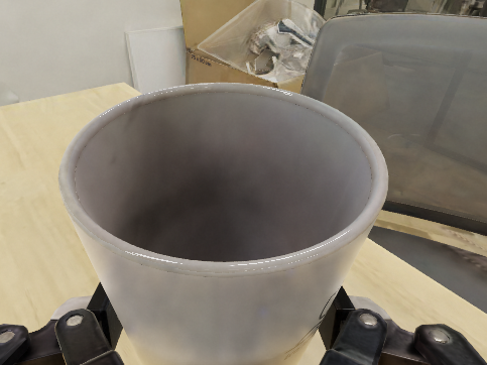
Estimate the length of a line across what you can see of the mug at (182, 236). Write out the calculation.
True size ≈ 5.8 cm
Edges: (78, 236), (367, 236)
Apparent size = 367 - 78 = 289 px
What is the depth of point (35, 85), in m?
1.433
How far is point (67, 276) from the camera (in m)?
0.278
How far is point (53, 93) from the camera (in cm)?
149.1
